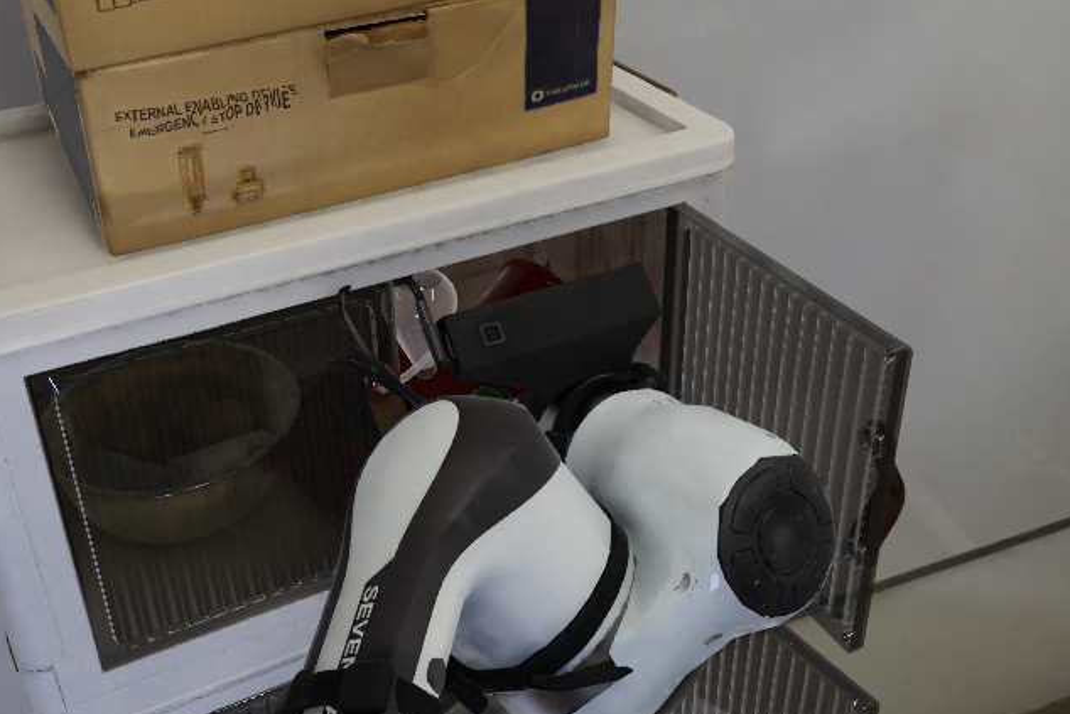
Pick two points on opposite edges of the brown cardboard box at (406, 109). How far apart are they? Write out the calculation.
Physical size: about 33.1 cm
Edge pixels: (52, 121), (610, 103)
Apparent size = sqrt((610 - 52)^2 + (121 - 103)^2) = 558 px
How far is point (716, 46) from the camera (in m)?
1.165
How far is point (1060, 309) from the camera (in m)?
1.535
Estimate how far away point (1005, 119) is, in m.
1.351
